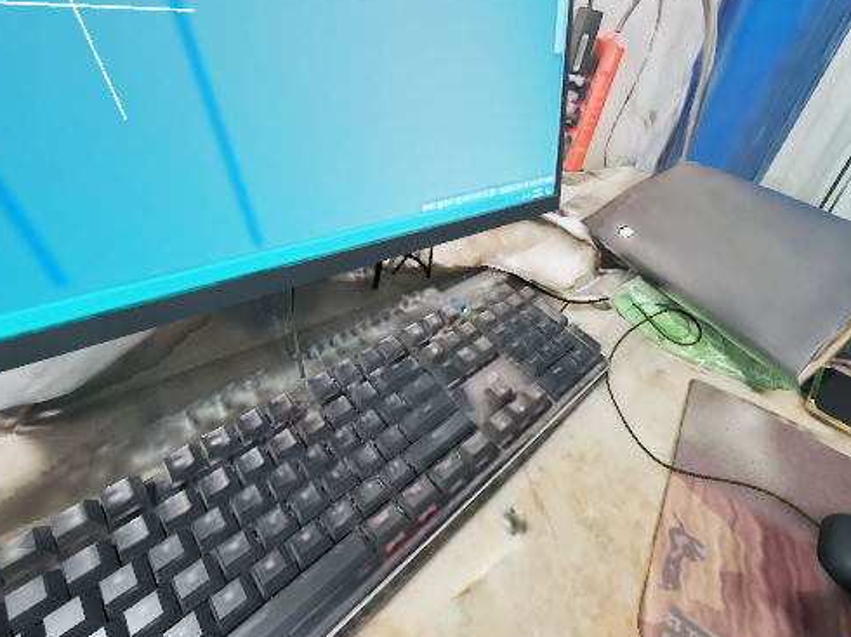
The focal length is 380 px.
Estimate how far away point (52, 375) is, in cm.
26.4
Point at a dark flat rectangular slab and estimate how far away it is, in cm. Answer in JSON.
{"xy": [700, 249], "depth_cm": 41.1}
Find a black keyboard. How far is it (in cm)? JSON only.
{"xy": [146, 566], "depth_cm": 19.4}
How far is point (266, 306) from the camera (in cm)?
34.5
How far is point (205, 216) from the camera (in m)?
0.200
